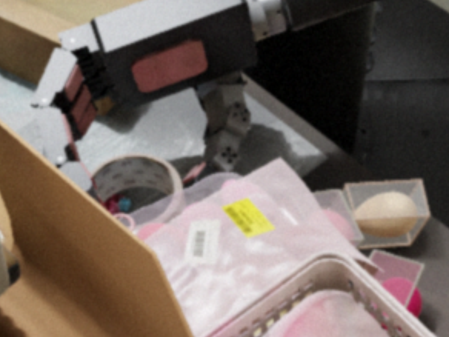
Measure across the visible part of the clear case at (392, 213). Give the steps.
True size ~ 6.7 cm
Edge pixels: (353, 216), (428, 211)
Size in the image = sqrt((428 - 353)**2 + (216 - 211)**2) = 75 px
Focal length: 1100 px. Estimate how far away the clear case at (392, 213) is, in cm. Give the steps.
Distance from the camera = focal length * true size / size in the image = 1100 * 6.7 / 75 = 98.3 cm
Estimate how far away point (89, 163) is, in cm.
109.8
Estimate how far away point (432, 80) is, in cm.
157.7
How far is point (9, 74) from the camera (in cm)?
118.3
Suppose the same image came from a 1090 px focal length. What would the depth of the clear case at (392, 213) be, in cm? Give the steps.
Distance from the camera = focal length * true size / size in the image = 1090 * 6.7 / 75 = 97.4 cm
